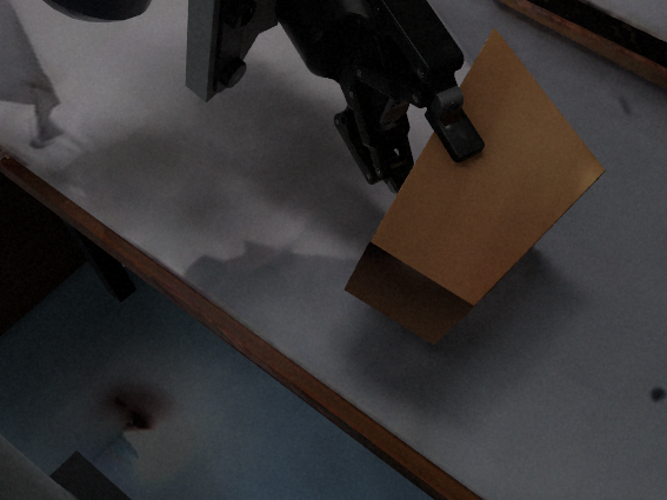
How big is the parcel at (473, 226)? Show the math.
Real size ≈ 17.1 cm
Edges: (411, 330), (550, 98)
Apparent size = √((550 − 411)² + (330 − 98)²) = 270 px
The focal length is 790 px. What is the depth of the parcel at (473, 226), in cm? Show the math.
Distance from the camera = focal length × real size / apparent size = 790 × 17.1 / 270 = 50.0 cm
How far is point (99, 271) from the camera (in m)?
1.462
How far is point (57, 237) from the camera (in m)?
1.503
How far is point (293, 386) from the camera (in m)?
0.569
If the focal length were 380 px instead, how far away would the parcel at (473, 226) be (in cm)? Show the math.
Distance from the camera = focal length × real size / apparent size = 380 × 17.1 / 270 = 24.1 cm
